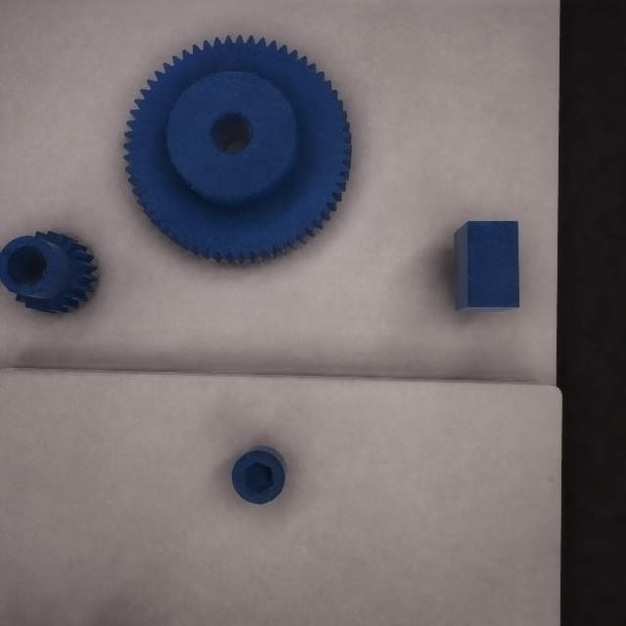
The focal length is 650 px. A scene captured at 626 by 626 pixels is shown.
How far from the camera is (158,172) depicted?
0.177 m

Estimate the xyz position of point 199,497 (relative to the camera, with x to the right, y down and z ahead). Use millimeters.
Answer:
(-29, 48, 168)

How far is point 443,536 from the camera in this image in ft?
0.540

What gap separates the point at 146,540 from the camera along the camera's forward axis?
0.549ft

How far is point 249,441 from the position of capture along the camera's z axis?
0.168 m

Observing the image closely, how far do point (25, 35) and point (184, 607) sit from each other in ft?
0.549

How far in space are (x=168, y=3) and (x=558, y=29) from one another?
11.3 cm

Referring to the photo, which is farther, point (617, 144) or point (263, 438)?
point (617, 144)

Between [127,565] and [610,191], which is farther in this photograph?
[610,191]

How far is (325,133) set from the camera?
6.93 inches

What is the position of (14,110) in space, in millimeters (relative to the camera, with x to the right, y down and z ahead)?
(-87, -59, 190)

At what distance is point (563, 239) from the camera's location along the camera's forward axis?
18.8 cm

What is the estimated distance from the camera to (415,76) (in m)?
0.186

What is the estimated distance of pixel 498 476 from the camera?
0.542 ft

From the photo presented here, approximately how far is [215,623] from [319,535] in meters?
0.035

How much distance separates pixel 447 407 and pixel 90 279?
0.103m
